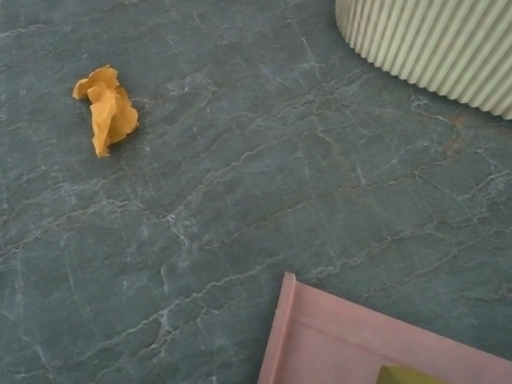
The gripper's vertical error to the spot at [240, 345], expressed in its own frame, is 0.05m down.
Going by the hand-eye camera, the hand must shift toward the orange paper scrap up.
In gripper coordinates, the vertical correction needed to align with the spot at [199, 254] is 0.03m down.
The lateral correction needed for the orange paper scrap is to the left.
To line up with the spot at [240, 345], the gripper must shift right.
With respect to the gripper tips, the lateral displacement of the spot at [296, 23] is 0.06m to the right.
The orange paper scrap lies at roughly 0.21m from the camera.
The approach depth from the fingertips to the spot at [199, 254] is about 0.08m.
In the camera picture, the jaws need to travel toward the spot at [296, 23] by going up.
